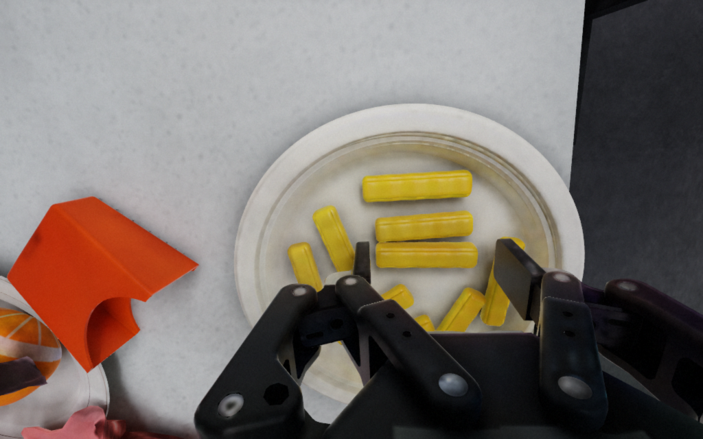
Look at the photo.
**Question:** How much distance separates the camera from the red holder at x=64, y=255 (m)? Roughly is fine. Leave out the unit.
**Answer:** 0.17

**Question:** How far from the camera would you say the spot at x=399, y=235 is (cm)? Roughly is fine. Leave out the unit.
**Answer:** 17

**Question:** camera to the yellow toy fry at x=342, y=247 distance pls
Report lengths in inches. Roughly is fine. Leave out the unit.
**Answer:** 7

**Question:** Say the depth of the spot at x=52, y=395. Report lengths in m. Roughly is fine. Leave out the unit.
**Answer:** 0.24

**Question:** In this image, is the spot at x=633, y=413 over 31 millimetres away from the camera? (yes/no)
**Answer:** Yes.

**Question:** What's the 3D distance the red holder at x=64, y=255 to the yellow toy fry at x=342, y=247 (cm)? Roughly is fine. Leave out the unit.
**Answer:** 14

